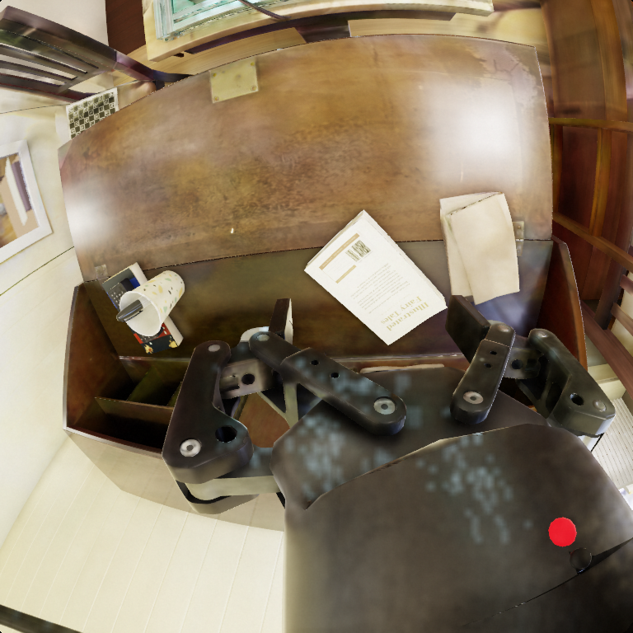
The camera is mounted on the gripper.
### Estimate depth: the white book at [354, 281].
Around 469 mm

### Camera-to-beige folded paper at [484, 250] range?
Around 425 mm

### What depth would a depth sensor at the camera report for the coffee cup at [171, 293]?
Around 493 mm

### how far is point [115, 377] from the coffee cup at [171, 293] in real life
Around 384 mm

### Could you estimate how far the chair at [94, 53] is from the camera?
Around 388 mm

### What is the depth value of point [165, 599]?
Around 408 mm

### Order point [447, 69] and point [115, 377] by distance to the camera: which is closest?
Point [447, 69]

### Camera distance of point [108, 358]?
Around 658 mm

